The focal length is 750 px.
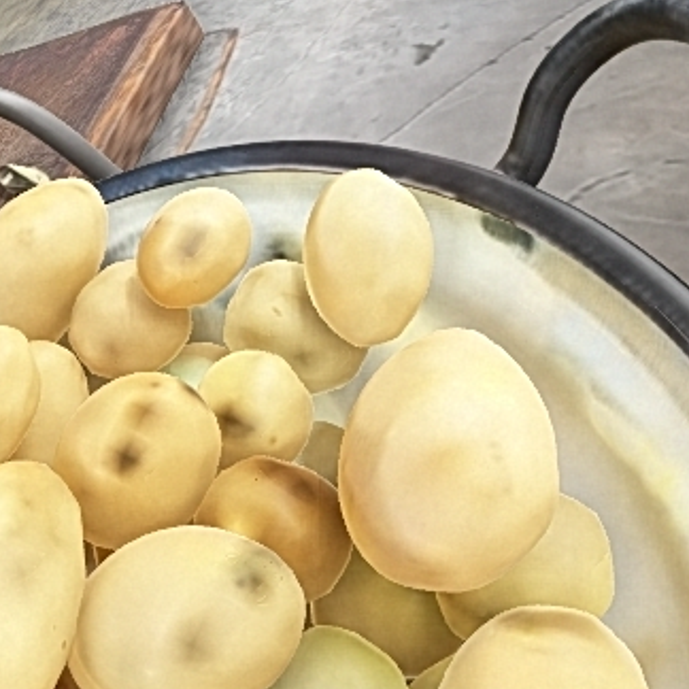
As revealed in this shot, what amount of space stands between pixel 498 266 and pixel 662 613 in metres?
0.132

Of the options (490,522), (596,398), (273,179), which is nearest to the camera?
(490,522)

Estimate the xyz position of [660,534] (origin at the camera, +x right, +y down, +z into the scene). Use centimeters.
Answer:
(9.7, 6.1, 21.4)

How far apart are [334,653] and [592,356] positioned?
0.123 m

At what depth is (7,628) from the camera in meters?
0.167

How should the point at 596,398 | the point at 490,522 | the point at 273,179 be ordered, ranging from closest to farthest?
the point at 490,522, the point at 596,398, the point at 273,179

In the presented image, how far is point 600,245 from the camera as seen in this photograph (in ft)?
0.757

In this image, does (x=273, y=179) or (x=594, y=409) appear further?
(x=273, y=179)

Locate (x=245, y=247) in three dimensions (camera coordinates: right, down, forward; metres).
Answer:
(-0.037, -0.035, 0.272)

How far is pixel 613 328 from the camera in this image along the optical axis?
0.232 metres

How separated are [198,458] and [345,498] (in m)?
0.053

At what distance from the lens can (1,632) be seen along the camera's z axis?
165mm

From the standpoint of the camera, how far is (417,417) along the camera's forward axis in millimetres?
189

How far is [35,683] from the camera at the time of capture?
0.168 metres

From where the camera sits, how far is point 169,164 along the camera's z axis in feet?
1.075

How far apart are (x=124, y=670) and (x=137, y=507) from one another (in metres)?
0.058

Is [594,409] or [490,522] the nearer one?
[490,522]

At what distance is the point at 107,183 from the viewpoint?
0.338 m

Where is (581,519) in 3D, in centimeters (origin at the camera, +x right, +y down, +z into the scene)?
(7.0, 5.3, 21.2)

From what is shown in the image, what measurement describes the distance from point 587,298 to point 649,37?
89 mm

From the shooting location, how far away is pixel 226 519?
22.5cm

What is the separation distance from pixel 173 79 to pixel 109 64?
2.02 inches
